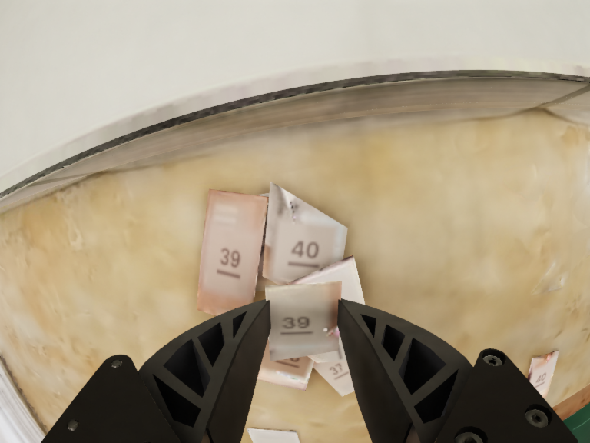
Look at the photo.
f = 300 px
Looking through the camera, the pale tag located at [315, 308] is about 111 millimeters away.
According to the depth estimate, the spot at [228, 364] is 65 millimeters from the camera.
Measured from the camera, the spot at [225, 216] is 144 millimeters away.
